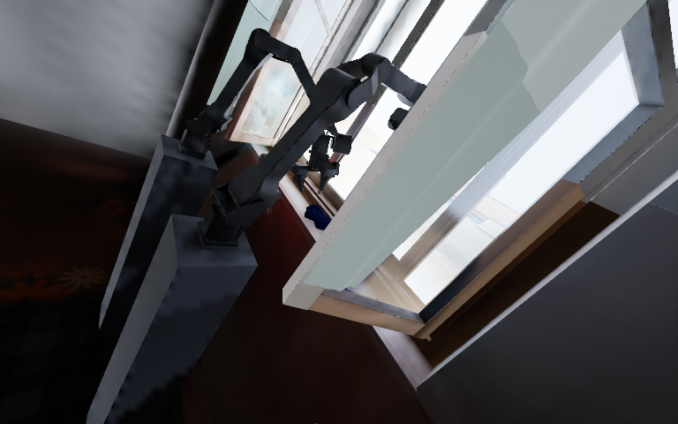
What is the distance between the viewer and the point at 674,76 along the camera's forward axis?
0.306 m

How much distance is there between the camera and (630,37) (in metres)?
0.284

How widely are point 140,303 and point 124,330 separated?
14.0 centimetres

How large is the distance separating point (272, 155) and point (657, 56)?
0.563m

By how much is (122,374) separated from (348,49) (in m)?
1.485

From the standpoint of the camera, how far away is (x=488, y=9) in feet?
0.758

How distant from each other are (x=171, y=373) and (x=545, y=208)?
35.27 inches

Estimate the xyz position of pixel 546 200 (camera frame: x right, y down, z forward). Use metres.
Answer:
(0.384, -0.022, 0.400)

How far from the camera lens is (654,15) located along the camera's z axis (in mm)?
256

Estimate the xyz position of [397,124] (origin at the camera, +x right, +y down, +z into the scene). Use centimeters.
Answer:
(18.3, -27.1, 67.4)

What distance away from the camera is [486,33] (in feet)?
0.734

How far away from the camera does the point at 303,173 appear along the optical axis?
0.706 m

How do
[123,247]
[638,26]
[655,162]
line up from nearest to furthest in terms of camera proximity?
[638,26] < [655,162] < [123,247]

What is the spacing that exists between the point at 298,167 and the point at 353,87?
0.363 meters

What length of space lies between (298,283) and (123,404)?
1.882ft

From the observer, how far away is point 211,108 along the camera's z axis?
23.98 inches

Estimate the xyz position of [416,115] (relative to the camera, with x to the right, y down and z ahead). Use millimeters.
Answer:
(93, -117, 261)

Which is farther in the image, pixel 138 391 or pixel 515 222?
pixel 138 391

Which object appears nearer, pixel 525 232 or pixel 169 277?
pixel 169 277

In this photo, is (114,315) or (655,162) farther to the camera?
(114,315)

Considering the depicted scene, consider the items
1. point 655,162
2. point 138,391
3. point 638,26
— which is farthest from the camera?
point 138,391

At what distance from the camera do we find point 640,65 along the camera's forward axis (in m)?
0.304

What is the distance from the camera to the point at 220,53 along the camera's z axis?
70.54 inches
